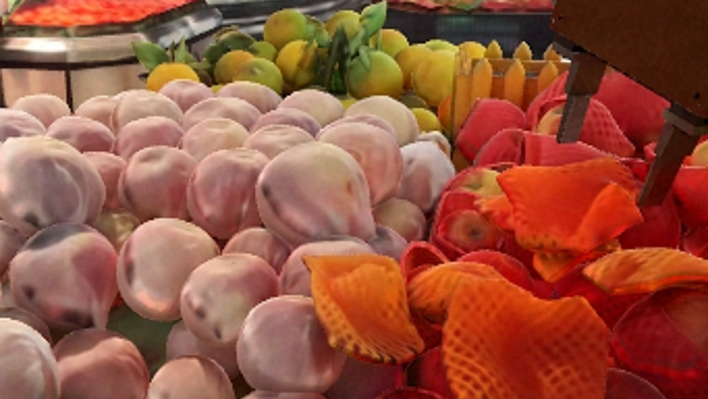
Query: Say the depth of point <266, 65>.
Result: The camera is 130.3 centimeters from point <266, 65>.
Query: What is the depth value of the pale apple located at <302, 204>?
Result: I'd estimate 70.5 centimeters.
Query: Based on this photo, what's the distance between the orange foam net located at <540, 196> and the pale apple located at <302, 204>?
Result: Around 19.1 centimeters.
Query: From this vantage point, how far off is the orange foam net located at <540, 196>?
Result: Roughly 63.5 centimeters.
